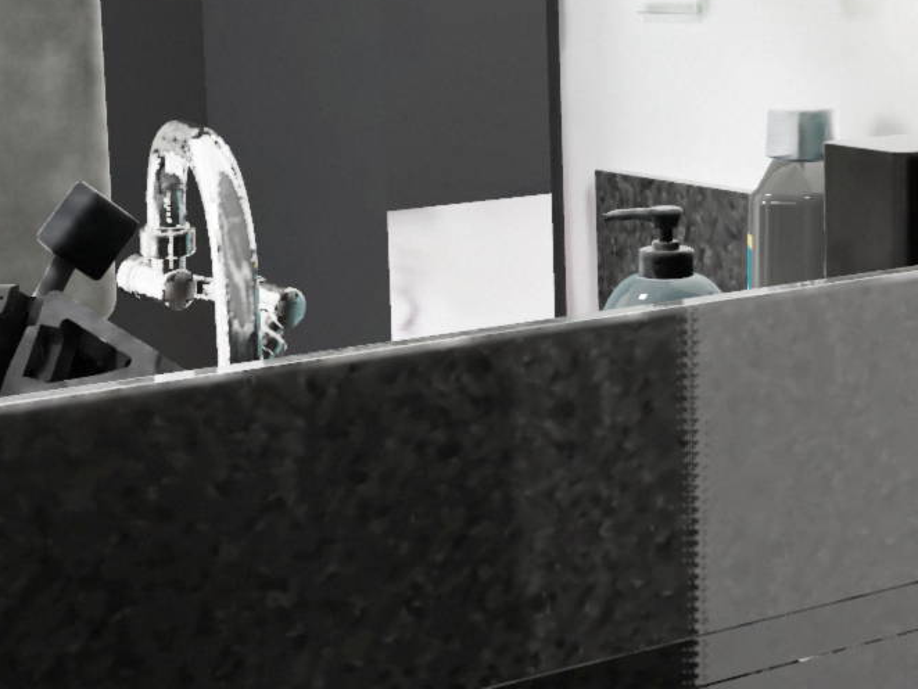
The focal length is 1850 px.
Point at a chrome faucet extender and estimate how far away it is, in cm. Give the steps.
Position in the image: (164, 268)
Opposite edges: (164, 227), (167, 307)
Span in the image = √((167 − 164)² + (307 − 227)²) = 80 px
Real span ≈ 3.9 cm
Depth = focal length × real span / span in the image = 1850 × 3.9 / 80 = 90.2 cm
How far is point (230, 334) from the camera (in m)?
0.758
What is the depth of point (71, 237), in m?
1.029
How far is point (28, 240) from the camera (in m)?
1.255
